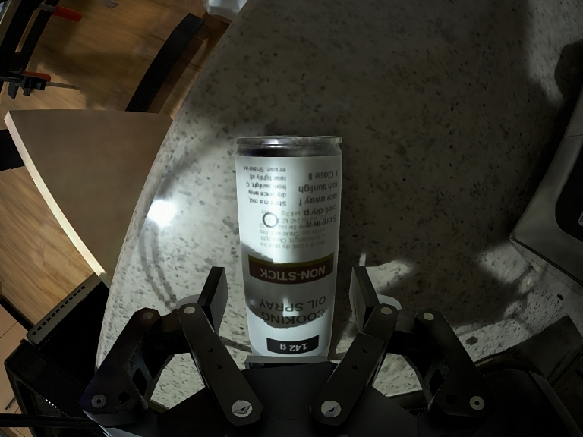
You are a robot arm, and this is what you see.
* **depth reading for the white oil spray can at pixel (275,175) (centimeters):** 11.4
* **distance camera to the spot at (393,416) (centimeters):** 7.0
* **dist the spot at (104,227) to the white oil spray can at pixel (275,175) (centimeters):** 36.7
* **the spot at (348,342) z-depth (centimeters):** 20.5
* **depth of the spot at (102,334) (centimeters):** 21.4
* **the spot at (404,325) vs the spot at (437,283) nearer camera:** spot at (404,325)
